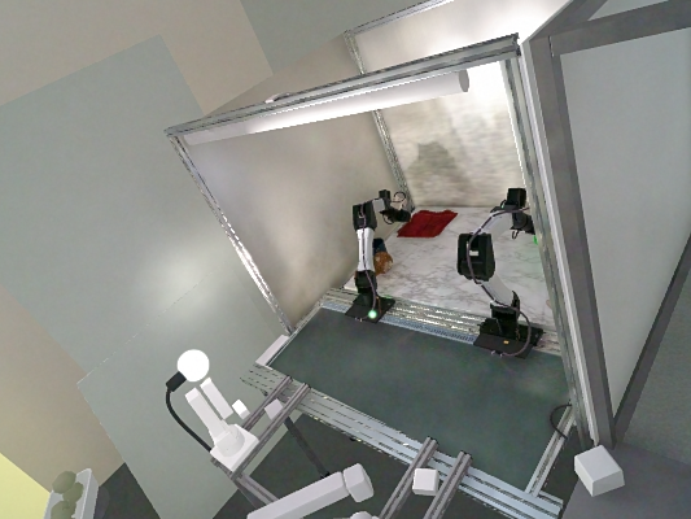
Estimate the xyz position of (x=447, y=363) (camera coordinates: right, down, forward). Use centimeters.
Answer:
(34.8, 35.6, 156.7)

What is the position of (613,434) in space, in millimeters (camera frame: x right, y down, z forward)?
(650, 424, 1133)

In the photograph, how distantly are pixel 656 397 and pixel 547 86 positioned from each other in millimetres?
950

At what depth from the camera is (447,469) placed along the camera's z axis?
4.151 feet

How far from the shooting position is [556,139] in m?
0.744

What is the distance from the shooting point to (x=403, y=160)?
8.007 ft

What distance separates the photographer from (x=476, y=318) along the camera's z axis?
1693mm

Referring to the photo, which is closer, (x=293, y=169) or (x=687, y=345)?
(x=687, y=345)

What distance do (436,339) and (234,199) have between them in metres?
0.951

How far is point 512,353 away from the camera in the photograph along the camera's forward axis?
1.490 meters

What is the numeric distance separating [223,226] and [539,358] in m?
1.215

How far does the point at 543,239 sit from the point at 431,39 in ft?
4.422

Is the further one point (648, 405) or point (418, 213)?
point (418, 213)

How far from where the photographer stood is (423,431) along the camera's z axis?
138.9 cm

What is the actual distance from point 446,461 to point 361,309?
80.8 cm

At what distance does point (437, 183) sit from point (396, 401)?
1.279 m

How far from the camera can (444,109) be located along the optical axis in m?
2.106

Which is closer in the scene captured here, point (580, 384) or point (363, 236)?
point (580, 384)

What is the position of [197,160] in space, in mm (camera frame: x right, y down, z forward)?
(-553, -370, 1670)

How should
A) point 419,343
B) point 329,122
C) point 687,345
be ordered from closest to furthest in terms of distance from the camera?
point 687,345 → point 419,343 → point 329,122

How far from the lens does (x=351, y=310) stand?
6.557ft

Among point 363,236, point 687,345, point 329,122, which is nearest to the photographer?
point 687,345

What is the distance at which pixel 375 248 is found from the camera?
2.210m
